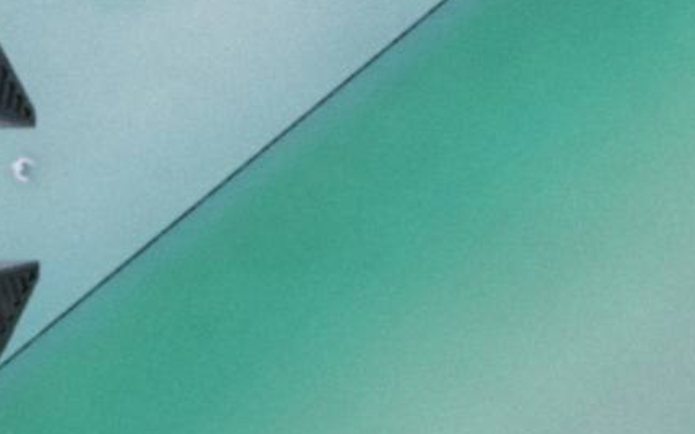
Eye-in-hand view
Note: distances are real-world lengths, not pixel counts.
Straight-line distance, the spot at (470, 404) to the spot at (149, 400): 10 centimeters.
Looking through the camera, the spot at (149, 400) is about 27 centimeters away.
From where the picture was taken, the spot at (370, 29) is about 26 centimeters away.
